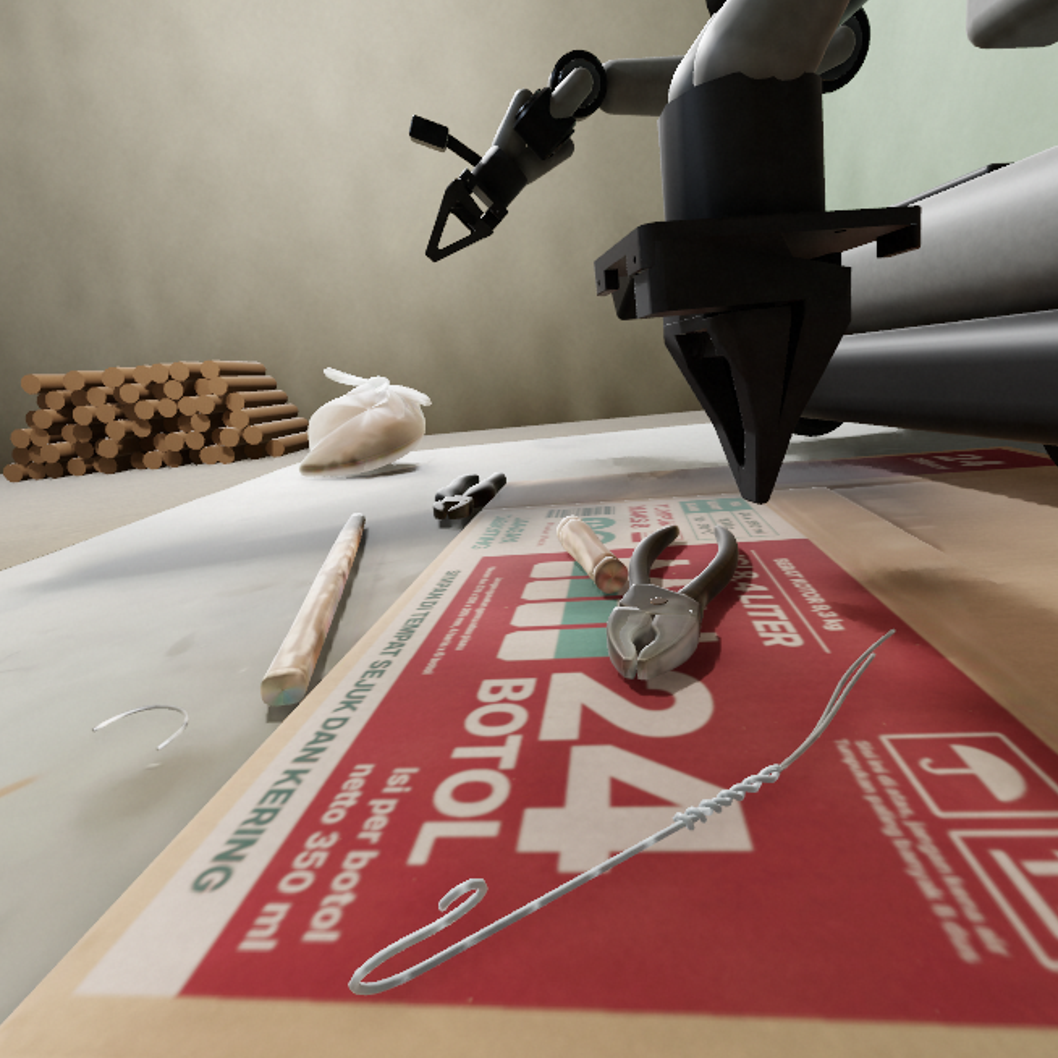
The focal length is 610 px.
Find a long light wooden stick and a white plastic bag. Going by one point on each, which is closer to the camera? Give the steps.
Long light wooden stick: pixel (306, 643), depth ≈ 22.8 cm
White plastic bag: pixel (389, 414), depth ≈ 73.8 cm
Depths: 22.8 < 73.8
Closer: long light wooden stick
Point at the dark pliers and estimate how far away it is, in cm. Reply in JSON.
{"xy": [670, 630], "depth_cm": 19.6}
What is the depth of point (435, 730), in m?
0.169
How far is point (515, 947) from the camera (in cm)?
10.3
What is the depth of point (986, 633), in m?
0.195
